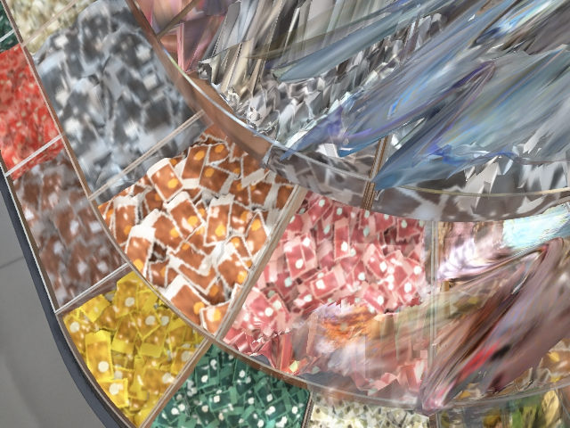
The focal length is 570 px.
the spot at <245, 195> distance from viewpoint	73.6 centimeters
the spot at <105, 342> distance from viewpoint	96.4 centimeters
the spot at <154, 270> distance from viewpoint	74.0 centimeters
the spot at <487, 341> distance from viewpoint	63.2 centimeters
